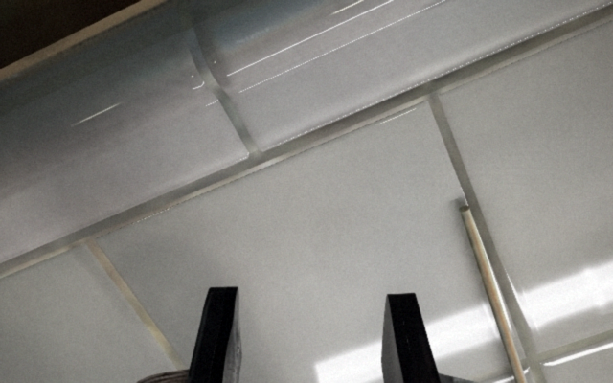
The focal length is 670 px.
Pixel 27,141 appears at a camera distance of 17 centimeters.
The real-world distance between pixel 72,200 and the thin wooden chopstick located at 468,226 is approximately 11 centimeters.
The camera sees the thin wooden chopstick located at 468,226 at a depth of 19 centimeters.
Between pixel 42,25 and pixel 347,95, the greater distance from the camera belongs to pixel 42,25.
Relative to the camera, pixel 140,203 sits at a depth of 19 centimeters.
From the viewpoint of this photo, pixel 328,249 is 20 centimeters away.
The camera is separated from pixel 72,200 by 19 centimeters.
